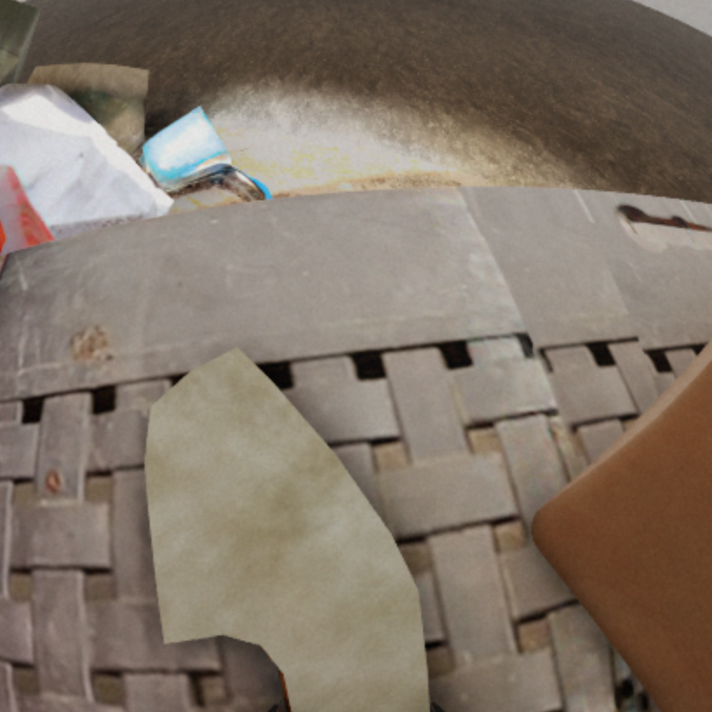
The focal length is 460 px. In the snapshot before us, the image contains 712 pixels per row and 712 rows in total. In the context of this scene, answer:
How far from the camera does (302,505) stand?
117 mm

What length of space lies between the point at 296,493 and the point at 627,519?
8.4 centimetres

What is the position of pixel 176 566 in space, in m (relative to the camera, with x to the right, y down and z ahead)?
(-0.048, 0.056, 0.105)

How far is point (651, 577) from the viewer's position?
0.273ft

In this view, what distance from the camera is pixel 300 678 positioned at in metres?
0.091

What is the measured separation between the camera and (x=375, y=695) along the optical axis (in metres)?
0.090

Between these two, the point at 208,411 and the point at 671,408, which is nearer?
the point at 671,408

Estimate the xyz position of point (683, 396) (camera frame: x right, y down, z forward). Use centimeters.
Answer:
(5.7, 0.6, 6.5)

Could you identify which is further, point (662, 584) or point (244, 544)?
point (244, 544)

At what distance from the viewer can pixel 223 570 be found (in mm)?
106

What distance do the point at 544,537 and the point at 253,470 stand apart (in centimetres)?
8.9

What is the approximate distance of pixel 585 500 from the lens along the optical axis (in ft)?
0.322

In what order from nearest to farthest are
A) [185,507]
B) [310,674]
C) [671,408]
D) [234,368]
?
[671,408], [310,674], [185,507], [234,368]

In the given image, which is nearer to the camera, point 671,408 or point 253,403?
point 671,408

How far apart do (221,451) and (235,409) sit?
0.014 meters

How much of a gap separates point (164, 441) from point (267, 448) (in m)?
0.032

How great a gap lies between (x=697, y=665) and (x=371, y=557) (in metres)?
0.097

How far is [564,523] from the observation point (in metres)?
0.109

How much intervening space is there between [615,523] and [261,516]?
90mm

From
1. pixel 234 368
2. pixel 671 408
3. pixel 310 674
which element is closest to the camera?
pixel 671 408

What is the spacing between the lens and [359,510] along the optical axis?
0.117 m

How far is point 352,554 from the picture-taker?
110 millimetres

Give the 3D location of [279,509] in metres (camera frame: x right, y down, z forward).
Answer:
(-0.020, 0.041, 0.116)
